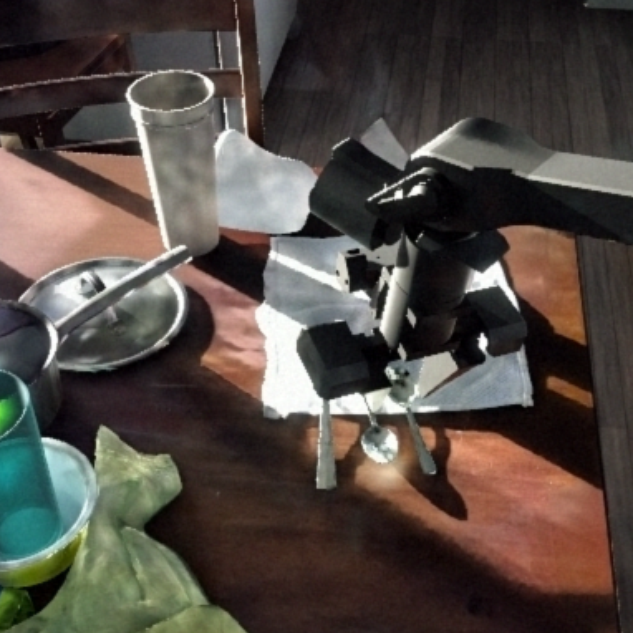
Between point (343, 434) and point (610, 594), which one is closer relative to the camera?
point (610, 594)

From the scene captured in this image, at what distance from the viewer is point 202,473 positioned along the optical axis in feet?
2.825

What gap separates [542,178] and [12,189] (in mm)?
863

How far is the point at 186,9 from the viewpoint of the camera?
1.326m

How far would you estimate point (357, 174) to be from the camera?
26.78 inches

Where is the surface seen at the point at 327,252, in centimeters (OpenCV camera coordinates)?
(1.3, -7.6, 111.4)

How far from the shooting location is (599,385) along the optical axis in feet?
6.511

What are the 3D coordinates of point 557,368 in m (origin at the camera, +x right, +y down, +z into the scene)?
(0.254, 0.055, 0.960)

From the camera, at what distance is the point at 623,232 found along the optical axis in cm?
54.1

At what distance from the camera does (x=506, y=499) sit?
2.723 ft

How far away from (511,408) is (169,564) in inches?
14.72

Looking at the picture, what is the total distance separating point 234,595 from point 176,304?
1.276 feet

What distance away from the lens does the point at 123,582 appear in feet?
2.399

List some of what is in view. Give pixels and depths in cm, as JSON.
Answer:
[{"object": "tall white container", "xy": [183, 174], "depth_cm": 103.3}, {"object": "small spoon", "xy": [400, 393], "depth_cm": 93.1}]

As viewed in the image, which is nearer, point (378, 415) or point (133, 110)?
point (378, 415)

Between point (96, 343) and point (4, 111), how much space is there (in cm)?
51.8

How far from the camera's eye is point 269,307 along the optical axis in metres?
1.039

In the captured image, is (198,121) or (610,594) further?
(198,121)
